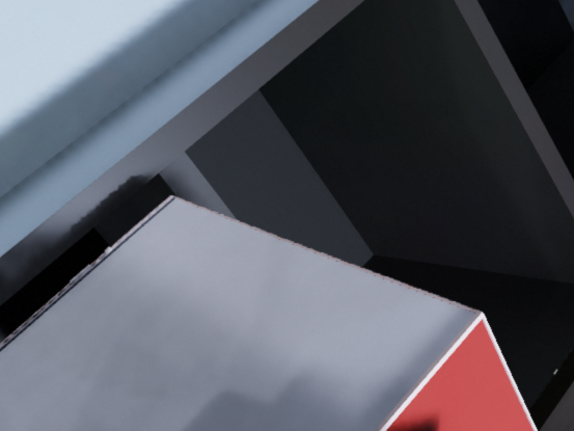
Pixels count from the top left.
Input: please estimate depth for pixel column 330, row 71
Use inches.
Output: It's roughly 23.2 inches from the lens.
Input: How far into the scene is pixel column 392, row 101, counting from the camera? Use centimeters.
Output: That's 55.3 centimeters.
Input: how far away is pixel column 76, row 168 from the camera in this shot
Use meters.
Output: That's 0.413 meters.
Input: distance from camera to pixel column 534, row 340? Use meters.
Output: Around 0.523 meters.
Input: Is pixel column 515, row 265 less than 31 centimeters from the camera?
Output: no
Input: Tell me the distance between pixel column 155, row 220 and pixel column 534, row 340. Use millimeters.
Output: Best guess: 370 millimeters.
